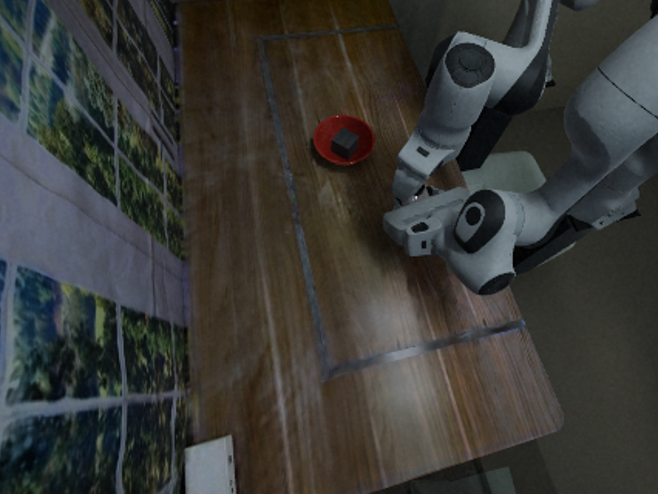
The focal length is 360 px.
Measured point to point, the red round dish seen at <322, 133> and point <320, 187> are 0.15 m apart.
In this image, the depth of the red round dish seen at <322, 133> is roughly 0.96 m.
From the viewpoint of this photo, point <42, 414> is 0.38 m away.
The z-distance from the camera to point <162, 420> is 0.65 m.
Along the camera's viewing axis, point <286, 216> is 0.91 m out.
